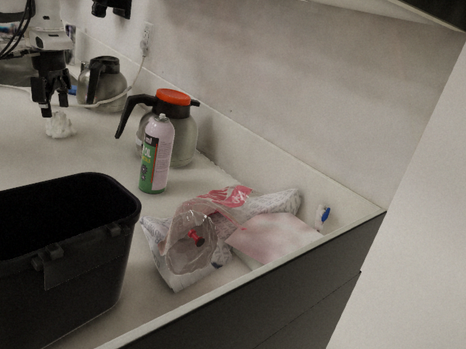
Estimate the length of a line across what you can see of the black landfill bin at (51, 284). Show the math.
Real size ~ 19.3 cm
Edges: (34, 182), (72, 331)
Size in the image = sqrt((72 - 34)**2 + (331 - 182)**2) = 154 px
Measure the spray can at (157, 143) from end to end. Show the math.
Real size ~ 18.5 cm
Edges: (151, 194), (162, 114)
Size in the image = sqrt((162 - 151)**2 + (194 - 114)**2) = 81 px
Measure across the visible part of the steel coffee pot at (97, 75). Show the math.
Real size ~ 15.5 cm
Edges: (77, 90), (121, 73)
Size in the image = sqrt((121 - 77)**2 + (90 - 73)**2) = 47 px
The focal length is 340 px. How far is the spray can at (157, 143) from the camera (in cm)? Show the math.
Distance = focal length * real size / size in the image = 340 * 18.5 / 81 = 77.7 cm
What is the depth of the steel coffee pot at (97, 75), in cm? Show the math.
Distance = focal length * real size / size in the image = 340 * 15.5 / 47 = 112.1 cm
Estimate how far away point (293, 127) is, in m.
0.775
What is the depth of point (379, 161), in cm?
63.6
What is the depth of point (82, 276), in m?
0.401
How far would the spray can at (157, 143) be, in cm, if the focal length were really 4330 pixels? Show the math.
Distance = focal length * real size / size in the image = 4330 * 18.5 / 81 = 989.0 cm
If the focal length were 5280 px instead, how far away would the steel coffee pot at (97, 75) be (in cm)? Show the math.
Distance = focal length * real size / size in the image = 5280 * 15.5 / 47 = 1741.3 cm
